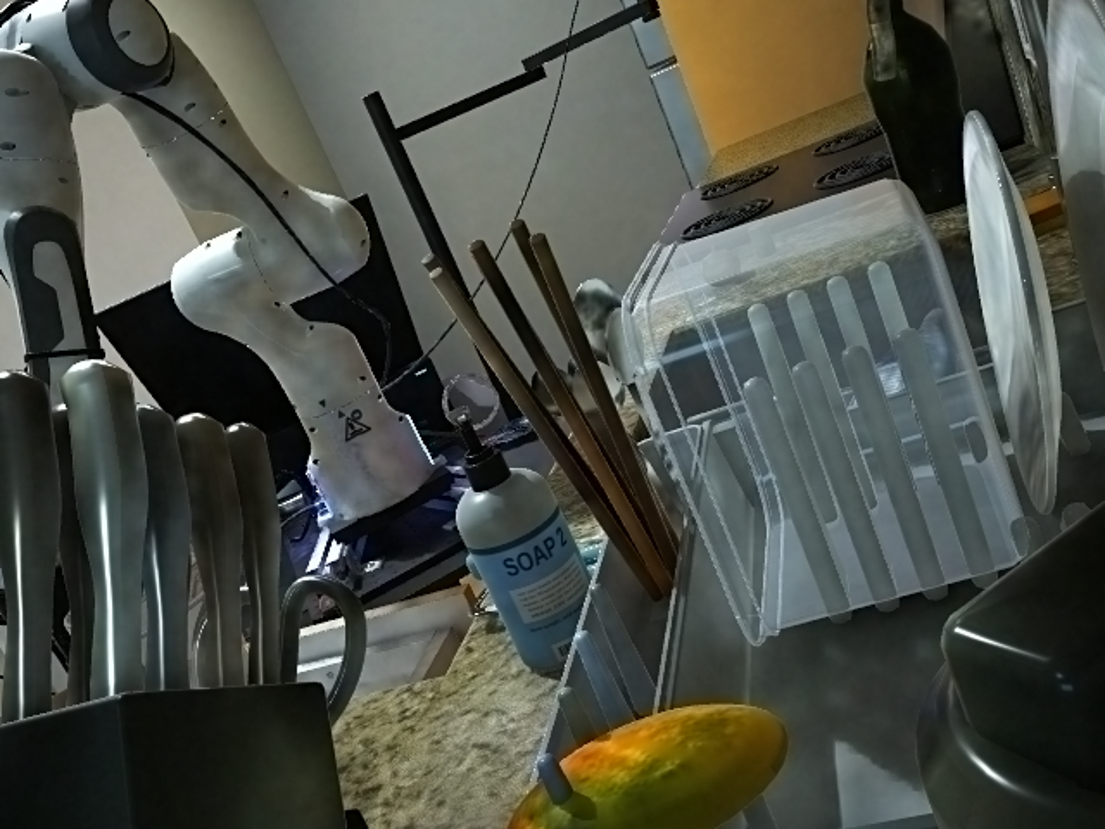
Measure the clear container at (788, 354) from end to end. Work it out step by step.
Real size: about 21.8 cm
Edge pixels: (759, 219), (879, 602)
Apparent size = sqrt((879 - 759)^2 + (602 - 219)^2) = 401 px
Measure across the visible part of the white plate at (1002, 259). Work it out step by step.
Real size: about 19.2 cm
Edge pixels: (979, 112), (1053, 504)
Apparent size = sqrt((1053 - 979)^2 + (504 - 112)^2) = 399 px
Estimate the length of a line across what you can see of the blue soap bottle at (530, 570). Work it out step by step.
Real size: about 6.5 cm
Edge pixels: (488, 590), (578, 548)
Apparent size = sqrt((578 - 488)^2 + (590 - 548)^2) = 99 px
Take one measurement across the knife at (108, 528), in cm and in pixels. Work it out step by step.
Real size: about 2.2 cm
Edge pixels: (81, 531), (146, 524)
Apparent size = sqrt((146 - 81)^2 + (531 - 524)^2) = 65 px
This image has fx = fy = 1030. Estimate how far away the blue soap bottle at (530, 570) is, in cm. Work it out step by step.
Distance from the camera = focal length * real size / apparent size = 1030 * 6.5 / 99 = 67.6 cm
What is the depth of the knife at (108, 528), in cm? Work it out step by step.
Distance from the camera = focal length * real size / apparent size = 1030 * 2.2 / 65 = 34.9 cm
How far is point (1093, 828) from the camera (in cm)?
16.0
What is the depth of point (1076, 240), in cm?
57.0
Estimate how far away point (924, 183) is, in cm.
134.9
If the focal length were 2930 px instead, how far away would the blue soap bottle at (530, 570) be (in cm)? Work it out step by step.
Distance from the camera = focal length * real size / apparent size = 2930 * 6.5 / 99 = 192.4 cm
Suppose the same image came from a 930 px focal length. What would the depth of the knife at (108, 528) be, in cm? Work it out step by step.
Distance from the camera = focal length * real size / apparent size = 930 * 2.2 / 65 = 31.5 cm
